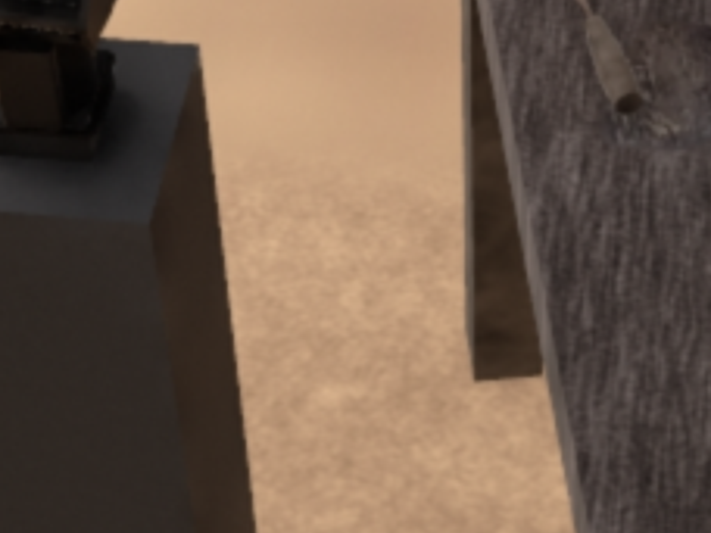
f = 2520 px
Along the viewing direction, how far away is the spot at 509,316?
247 cm
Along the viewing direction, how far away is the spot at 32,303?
140 cm
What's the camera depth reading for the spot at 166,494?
151 cm
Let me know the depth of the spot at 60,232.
135 cm
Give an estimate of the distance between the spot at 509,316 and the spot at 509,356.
6 cm
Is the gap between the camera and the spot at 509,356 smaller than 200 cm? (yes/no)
no
